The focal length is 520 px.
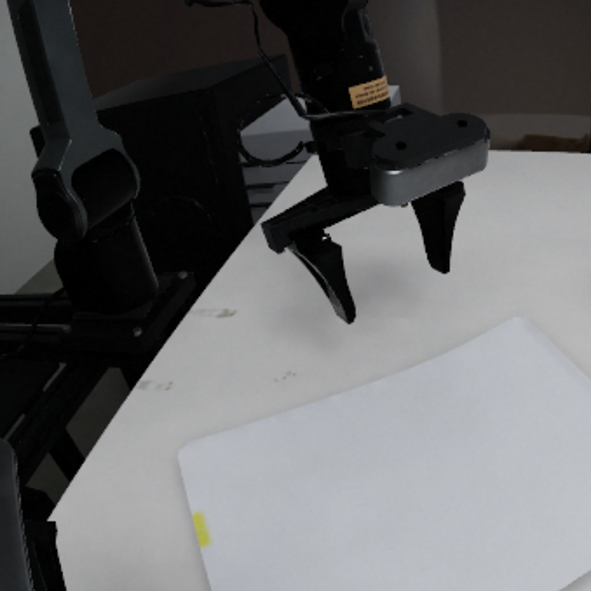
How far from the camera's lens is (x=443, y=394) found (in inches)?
14.92

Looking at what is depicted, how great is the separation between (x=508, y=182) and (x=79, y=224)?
597mm

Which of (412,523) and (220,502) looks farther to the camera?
(220,502)

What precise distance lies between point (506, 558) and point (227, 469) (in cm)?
19.7

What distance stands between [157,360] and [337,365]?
0.178 metres

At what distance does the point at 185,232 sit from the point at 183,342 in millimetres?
758

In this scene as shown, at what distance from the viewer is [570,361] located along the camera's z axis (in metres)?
0.378

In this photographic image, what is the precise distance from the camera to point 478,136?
0.279m

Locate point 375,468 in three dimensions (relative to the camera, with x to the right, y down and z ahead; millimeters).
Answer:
(52, 115, 333)

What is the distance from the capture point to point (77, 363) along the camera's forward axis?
54.8 centimetres

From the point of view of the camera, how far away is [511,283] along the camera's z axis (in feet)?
1.643

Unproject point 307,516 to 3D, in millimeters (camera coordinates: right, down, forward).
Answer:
(6, 139, 310)

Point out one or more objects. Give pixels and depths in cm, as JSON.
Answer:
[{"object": "white paper", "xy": [475, 518], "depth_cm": 28.3}]

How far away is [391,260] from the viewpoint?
57.9 centimetres

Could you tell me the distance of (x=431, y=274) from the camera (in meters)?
0.540

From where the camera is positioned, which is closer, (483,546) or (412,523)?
(483,546)

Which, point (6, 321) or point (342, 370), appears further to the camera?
point (6, 321)

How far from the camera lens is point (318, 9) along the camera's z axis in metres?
0.282
